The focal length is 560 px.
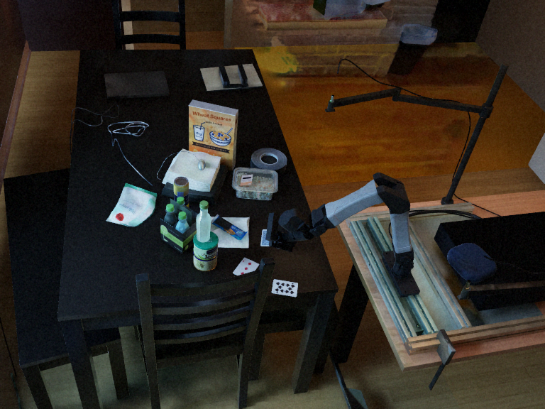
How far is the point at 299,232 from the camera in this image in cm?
181.5

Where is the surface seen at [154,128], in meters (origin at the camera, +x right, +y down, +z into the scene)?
(-0.543, -0.350, 2.560)

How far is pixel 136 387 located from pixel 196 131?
3.721 ft

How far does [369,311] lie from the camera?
283.9cm

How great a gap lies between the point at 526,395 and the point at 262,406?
1230 mm

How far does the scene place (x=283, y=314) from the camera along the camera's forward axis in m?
2.24

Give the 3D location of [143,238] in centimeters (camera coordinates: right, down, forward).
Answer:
(-47.5, 12.7, 205.7)

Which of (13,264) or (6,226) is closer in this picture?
(13,264)

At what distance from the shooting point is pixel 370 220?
2.22 meters

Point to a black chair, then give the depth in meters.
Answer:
(206, 342), 2.099 meters

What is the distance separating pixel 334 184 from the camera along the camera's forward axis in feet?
11.61

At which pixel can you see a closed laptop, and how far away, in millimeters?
(150, 83), 2800 millimeters

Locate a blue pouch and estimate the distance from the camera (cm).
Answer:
[468,267], 192.5 cm

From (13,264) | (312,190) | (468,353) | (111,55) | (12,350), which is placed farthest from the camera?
(312,190)

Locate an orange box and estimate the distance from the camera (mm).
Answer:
(206, 138), 2308 mm

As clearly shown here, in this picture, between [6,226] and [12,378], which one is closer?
[12,378]

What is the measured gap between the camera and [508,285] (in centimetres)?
152.1

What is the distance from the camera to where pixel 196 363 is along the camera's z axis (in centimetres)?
253.3

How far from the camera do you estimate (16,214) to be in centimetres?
249.5

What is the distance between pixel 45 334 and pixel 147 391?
1.840 feet

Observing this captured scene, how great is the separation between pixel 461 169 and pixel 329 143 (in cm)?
165.2
